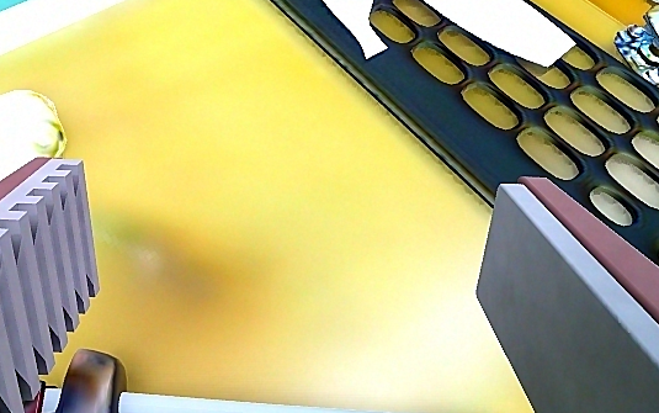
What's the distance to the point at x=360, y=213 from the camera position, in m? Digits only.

0.265

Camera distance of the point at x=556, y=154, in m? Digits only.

0.292

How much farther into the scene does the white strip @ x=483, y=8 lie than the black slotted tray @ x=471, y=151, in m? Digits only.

0.051

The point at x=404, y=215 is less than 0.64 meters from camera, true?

Yes

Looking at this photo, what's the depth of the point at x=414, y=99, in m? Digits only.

0.298

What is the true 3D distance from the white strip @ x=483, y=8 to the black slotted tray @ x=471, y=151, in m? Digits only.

0.105

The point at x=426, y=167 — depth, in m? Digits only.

0.282

